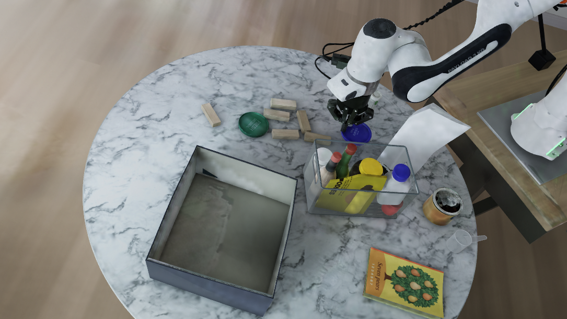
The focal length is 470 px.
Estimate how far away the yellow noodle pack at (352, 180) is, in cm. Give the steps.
True span ≈ 13.0 cm
Edges: (330, 179), (385, 183)
Span in the image = √((385 - 330)² + (183 - 179)²) = 55 px
Depth = focal length · true span / span in the image = 470 · 13.0 / 55 = 111.1 cm
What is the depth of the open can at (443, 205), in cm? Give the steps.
True span ≈ 10.6 cm
Edges: (429, 220), (456, 192)
Span in the image = √((456 - 429)² + (220 - 192)²) = 39 px
Depth = focal length · true span / span in the image = 470 · 10.6 / 39 = 127.7 cm
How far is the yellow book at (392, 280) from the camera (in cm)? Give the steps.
True span ≈ 19.3 cm
Edges: (366, 271), (442, 297)
Span in the image = √((442 - 366)² + (297 - 271)²) = 80 px
Depth = focal length · true span / span in the image = 470 · 19.3 / 80 = 113.4 cm
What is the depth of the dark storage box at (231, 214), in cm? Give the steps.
True span ≈ 33.1 cm
Edges: (203, 297), (249, 162)
Span in the image = √((249 - 203)² + (297 - 162)²) = 143 px
Depth = focal length · true span / span in the image = 470 · 33.1 / 143 = 108.8 cm
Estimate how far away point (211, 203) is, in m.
1.18
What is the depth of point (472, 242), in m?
1.26
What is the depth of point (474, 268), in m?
1.22
